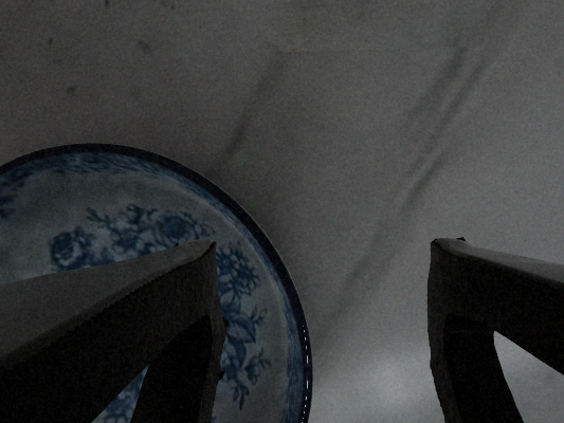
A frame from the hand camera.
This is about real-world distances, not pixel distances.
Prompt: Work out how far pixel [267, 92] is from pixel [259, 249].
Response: Approximately 7.0 cm

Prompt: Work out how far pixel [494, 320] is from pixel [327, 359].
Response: Approximately 14.6 cm

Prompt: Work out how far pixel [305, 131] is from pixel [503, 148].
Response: Approximately 6.3 cm

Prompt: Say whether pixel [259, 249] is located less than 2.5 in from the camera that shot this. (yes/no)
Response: No

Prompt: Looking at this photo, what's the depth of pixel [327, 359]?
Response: Approximately 20.7 cm

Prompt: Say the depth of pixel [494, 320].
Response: Approximately 6.7 cm

